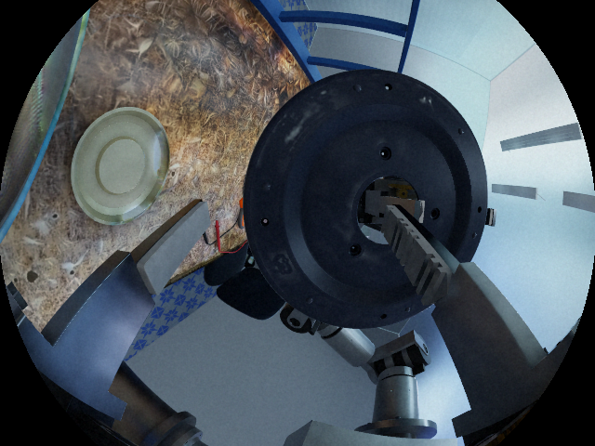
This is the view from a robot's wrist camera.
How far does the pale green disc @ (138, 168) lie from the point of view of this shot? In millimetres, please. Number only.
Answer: 216
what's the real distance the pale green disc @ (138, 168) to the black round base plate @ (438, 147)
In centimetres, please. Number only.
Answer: 32.3
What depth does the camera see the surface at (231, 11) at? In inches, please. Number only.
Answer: 8.2
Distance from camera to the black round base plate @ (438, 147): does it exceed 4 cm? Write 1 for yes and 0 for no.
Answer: 1
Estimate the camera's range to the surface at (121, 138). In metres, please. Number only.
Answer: 0.174
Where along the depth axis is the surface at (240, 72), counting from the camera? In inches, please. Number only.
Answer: 12.7
